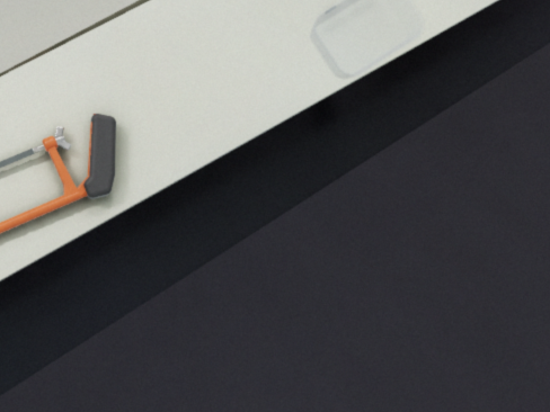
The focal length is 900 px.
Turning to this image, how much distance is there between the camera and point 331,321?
183.0cm

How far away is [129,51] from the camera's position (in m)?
1.02

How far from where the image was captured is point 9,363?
1650 millimetres

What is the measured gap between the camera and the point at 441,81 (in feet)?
6.44

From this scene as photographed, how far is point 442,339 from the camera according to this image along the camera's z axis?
1888mm

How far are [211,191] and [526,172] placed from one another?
69.8cm

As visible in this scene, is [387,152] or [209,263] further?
[387,152]

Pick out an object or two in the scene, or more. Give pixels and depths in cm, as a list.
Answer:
- clear plastic box (352, 28): 105.4 cm
- orange hacksaw (98, 161): 97.2 cm

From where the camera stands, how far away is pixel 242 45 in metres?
1.06

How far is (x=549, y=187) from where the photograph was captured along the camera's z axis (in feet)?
6.56

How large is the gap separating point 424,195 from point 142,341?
26.19 inches

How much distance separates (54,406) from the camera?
166.4 cm

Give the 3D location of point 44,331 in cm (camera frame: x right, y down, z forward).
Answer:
(-43.7, 23.9, 167.4)

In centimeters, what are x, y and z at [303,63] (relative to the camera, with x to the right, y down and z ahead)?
(3.4, -17.1, 107.5)

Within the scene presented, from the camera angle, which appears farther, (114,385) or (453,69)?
(453,69)

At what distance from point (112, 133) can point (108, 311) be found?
2.615 ft

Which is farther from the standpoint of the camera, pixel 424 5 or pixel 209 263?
pixel 209 263

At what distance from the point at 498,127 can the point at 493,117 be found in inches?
0.98
